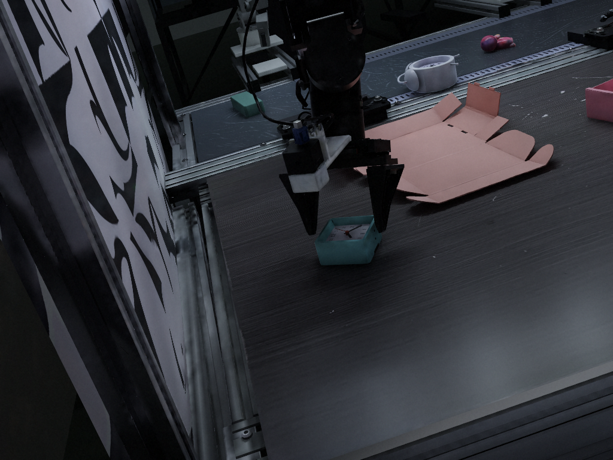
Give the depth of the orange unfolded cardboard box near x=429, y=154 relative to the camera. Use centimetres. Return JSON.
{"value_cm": 94.1}
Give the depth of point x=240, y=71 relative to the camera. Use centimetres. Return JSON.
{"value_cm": 172.1}
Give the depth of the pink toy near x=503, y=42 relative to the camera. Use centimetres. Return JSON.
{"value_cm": 135.4}
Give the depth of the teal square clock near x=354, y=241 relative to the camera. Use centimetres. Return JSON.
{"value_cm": 69.7}
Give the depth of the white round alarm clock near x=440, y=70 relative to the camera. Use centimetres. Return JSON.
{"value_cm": 119.0}
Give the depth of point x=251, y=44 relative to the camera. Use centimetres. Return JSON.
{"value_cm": 181.9}
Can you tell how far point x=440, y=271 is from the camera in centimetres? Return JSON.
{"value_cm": 65.7}
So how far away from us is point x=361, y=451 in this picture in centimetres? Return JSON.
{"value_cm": 47.2}
